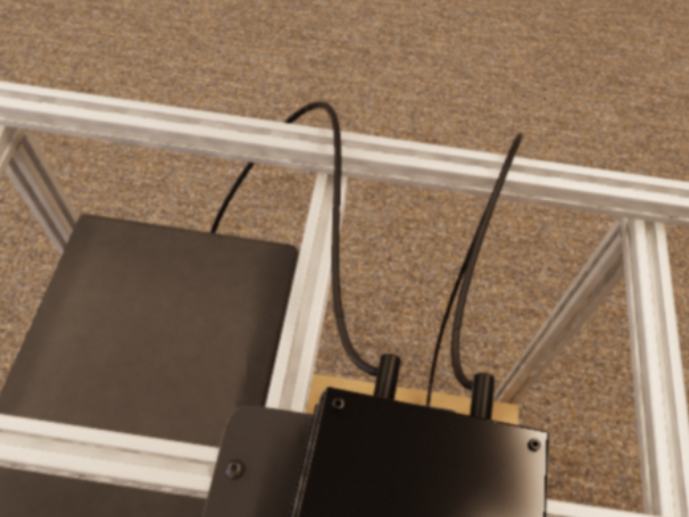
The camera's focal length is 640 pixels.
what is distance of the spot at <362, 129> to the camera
110.1 cm.
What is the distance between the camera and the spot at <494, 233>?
99.9 cm.
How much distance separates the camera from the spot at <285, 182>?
103.6 cm.
